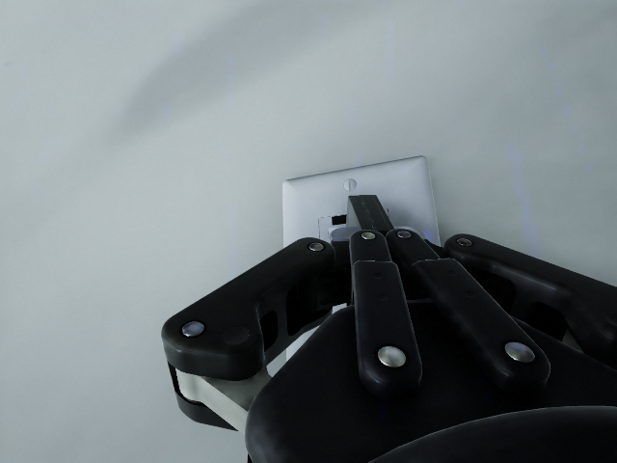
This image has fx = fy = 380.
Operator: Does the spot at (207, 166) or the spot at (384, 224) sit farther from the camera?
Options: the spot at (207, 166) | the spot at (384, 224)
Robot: the spot at (207, 166)
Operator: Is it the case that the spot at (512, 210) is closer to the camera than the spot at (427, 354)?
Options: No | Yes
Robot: No
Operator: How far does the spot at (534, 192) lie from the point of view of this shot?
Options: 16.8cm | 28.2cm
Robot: 16.8cm
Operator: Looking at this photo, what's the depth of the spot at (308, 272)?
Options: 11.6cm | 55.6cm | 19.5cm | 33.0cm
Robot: 11.6cm
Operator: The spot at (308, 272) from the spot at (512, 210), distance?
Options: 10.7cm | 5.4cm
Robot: 10.7cm
